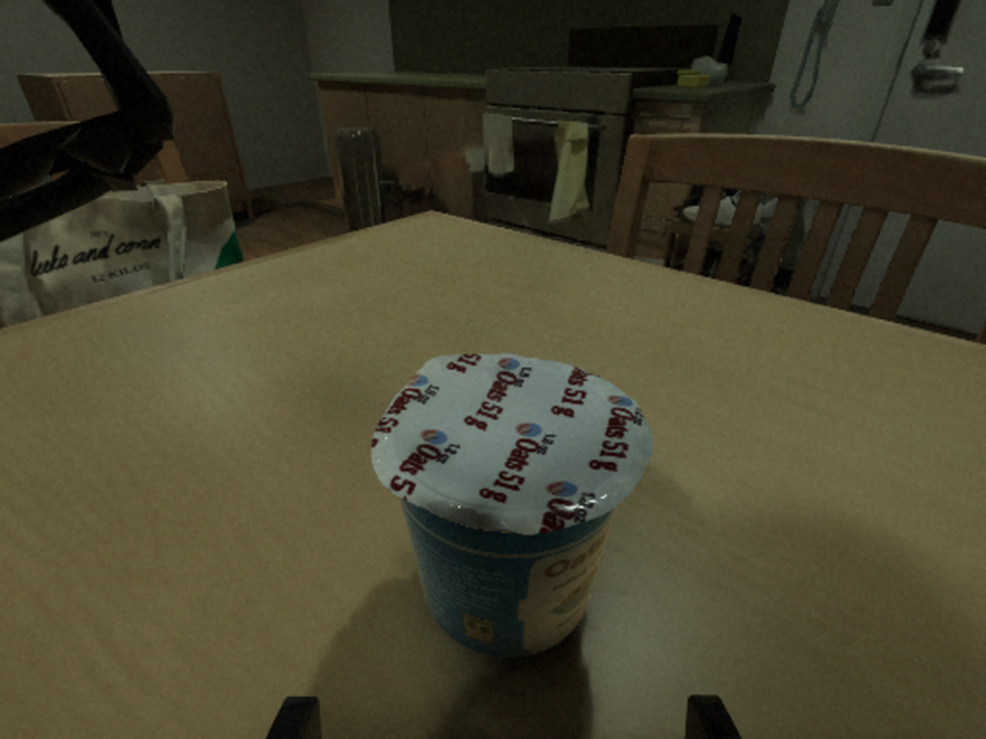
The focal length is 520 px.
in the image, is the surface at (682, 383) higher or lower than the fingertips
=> higher
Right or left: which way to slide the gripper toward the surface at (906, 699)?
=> right
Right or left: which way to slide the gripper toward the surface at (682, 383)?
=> right
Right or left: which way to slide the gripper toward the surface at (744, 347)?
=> right
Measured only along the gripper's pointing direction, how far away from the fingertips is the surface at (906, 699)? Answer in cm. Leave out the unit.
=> 4.2
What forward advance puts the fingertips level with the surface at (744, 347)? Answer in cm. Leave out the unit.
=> 28.3
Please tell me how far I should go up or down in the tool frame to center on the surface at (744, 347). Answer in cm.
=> up: 5.1
